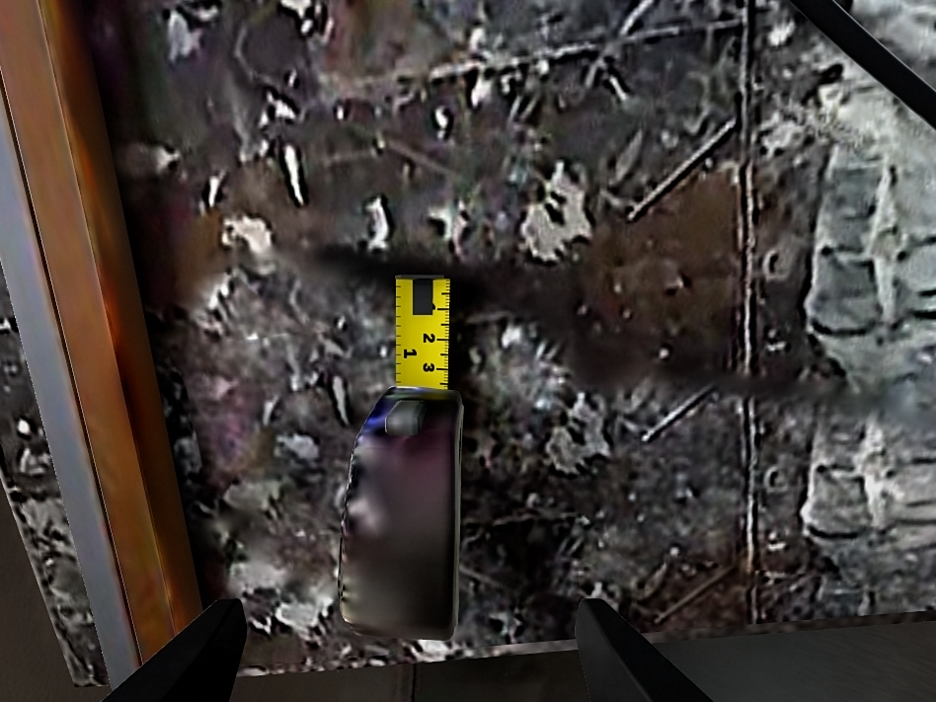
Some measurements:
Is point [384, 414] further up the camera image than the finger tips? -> Yes
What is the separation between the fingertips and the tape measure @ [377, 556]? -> Approximately 0.022 meters
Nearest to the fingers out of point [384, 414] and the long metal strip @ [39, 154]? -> Point [384, 414]
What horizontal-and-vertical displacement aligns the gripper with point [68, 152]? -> 0.103 meters to the left, 0.094 meters up
